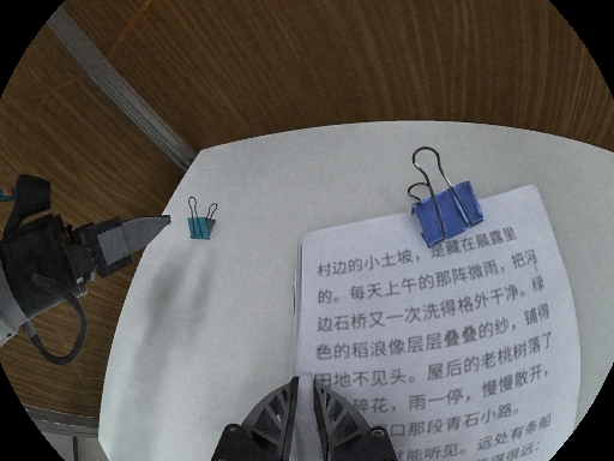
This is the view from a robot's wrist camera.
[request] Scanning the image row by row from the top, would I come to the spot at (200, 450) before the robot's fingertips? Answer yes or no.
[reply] No.
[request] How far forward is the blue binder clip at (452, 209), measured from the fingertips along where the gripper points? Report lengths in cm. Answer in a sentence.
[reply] The forward distance from the fingertips along the gripper's pointing direction to the blue binder clip at (452, 209) is 2.0cm.
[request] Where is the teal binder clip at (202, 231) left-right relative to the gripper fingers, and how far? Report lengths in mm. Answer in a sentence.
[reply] The horizontal offset in the image from the tool tip to the teal binder clip at (202, 231) is 134mm left.
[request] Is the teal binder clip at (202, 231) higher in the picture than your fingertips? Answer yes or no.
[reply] Yes.
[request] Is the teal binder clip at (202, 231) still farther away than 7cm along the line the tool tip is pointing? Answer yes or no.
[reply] Yes
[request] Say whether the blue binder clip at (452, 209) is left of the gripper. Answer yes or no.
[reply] No
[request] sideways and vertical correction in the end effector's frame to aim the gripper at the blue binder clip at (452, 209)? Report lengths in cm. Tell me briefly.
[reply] Go 10.4cm right and 11.9cm up.
